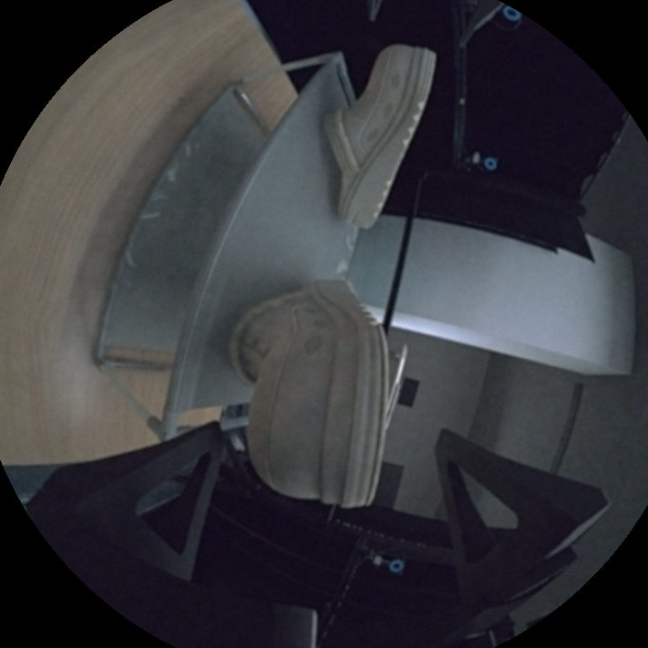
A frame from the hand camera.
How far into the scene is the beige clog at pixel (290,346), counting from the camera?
About 11.6 centimetres.
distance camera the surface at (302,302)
About 21.0 centimetres.
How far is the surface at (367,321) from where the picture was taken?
About 13.0 centimetres.
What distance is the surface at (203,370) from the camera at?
About 18.5 centimetres.
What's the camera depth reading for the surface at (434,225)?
About 169.3 centimetres.
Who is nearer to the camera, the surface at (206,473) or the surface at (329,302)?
The surface at (206,473).
